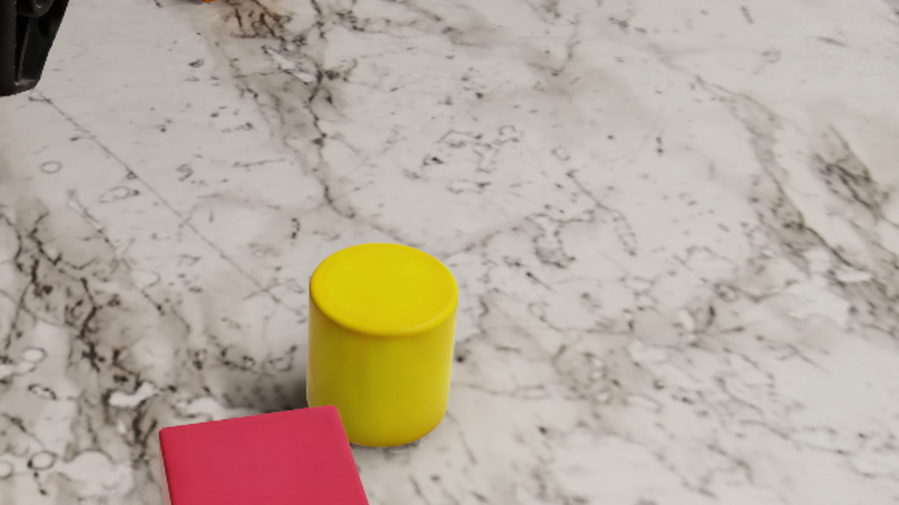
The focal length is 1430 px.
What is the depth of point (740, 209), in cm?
36.4
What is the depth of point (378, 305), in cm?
28.0
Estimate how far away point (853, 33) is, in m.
0.444
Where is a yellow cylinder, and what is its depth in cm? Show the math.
Position in the image: (386, 317)
Endpoints: (369, 446), (388, 243)
Size in the image = sqrt((388 - 369)^2 + (446 - 243)^2) = 204 px
Real size ≈ 4.1 cm
Distance = focal length * real size / size in the image = 1430 * 4.1 / 204 = 28.7 cm
